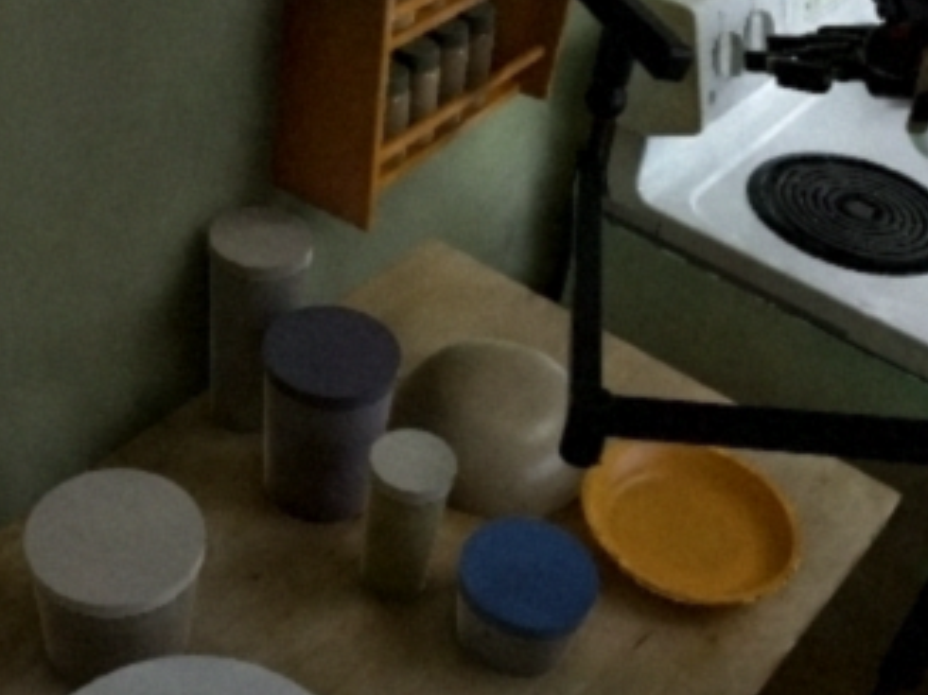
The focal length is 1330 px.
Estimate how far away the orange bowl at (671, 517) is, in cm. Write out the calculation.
True size ~ 18.1 cm
Edge pixels: (582, 514), (800, 532)
Apparent size = sqrt((800 - 582)**2 + (532 - 514)**2) = 219 px
Depth = focal length * true size / apparent size = 1330 * 18.1 / 219 = 109.9 cm
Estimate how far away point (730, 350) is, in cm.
150.5
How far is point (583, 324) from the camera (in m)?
0.995
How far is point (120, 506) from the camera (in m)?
0.943
